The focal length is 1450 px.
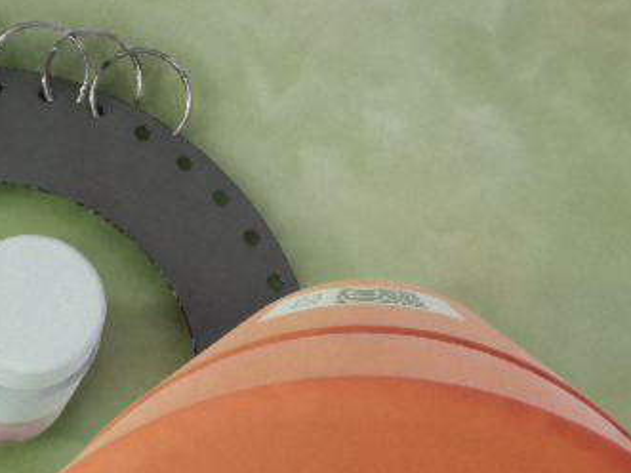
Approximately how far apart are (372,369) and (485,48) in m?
0.305

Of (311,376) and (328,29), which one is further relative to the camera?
(328,29)

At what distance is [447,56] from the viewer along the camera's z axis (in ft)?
1.191

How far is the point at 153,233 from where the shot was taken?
1.037 ft

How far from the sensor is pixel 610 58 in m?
0.379

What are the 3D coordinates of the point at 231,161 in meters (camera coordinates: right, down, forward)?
(-0.019, -0.017, 0.334)

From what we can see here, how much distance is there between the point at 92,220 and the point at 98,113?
26 millimetres

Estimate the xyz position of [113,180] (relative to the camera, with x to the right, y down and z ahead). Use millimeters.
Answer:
(-44, -12, 317)

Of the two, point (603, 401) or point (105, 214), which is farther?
point (603, 401)

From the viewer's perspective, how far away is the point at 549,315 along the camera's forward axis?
0.345 meters

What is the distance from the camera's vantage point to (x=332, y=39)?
354 mm

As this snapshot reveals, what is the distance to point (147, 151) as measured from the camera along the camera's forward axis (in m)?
0.322

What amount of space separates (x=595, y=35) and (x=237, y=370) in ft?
1.041

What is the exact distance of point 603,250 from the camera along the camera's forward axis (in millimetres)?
357

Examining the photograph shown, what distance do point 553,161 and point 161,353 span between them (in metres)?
0.113

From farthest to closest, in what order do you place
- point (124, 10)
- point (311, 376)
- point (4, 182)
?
point (124, 10)
point (4, 182)
point (311, 376)

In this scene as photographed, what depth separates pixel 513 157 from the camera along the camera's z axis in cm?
35.8

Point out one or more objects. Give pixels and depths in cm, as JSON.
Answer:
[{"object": "grey ring", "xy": [143, 193], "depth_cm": 31.9}]
